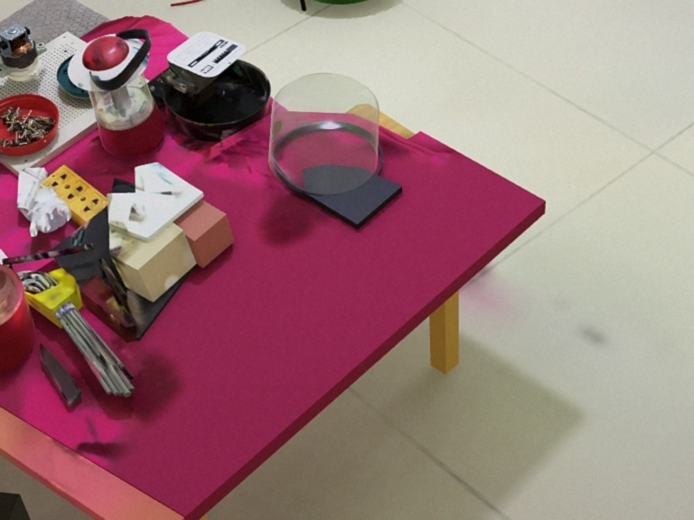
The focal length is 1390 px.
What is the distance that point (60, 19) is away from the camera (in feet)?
8.597

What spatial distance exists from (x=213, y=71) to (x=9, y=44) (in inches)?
14.74

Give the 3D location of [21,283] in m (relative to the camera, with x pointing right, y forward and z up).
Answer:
(-0.457, 1.952, -0.034)

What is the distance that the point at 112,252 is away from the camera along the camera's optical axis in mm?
2003

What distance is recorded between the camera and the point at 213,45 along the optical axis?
2.282 metres

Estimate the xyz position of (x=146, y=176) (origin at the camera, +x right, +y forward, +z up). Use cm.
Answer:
(-30.0, 209.0, 12.5)

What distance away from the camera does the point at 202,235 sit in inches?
79.90

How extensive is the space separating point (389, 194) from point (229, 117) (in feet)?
1.172

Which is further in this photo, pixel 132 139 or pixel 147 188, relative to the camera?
pixel 132 139

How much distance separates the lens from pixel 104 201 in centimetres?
218.2

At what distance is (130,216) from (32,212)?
0.706 ft

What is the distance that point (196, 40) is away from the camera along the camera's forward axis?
2297mm

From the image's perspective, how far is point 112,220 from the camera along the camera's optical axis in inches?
80.04

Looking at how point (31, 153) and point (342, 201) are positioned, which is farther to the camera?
point (31, 153)

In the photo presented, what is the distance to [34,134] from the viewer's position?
2.276 meters

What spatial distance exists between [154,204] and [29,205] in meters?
0.251

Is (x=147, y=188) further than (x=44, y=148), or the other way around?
(x=44, y=148)
